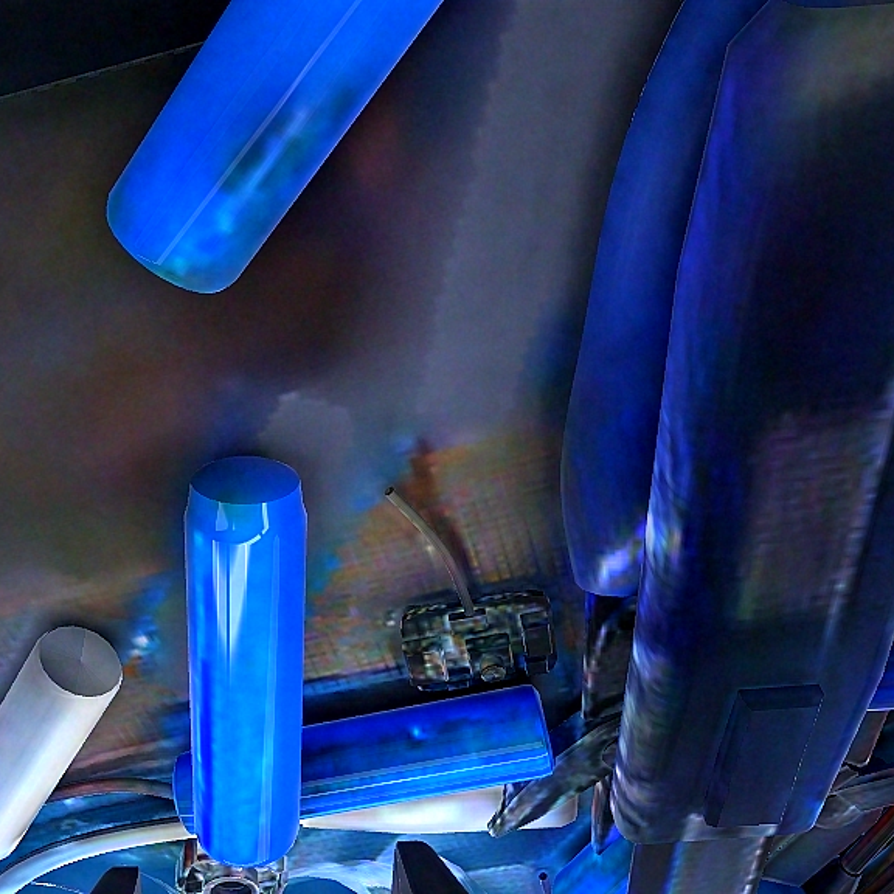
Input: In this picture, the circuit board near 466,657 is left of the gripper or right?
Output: Right.
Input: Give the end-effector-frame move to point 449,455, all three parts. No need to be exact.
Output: Approximately 0.02 meters right, 0.03 meters up and 0.04 meters forward.
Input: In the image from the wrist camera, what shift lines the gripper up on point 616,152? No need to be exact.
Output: Move 0.04 meters right and 0.07 meters up.
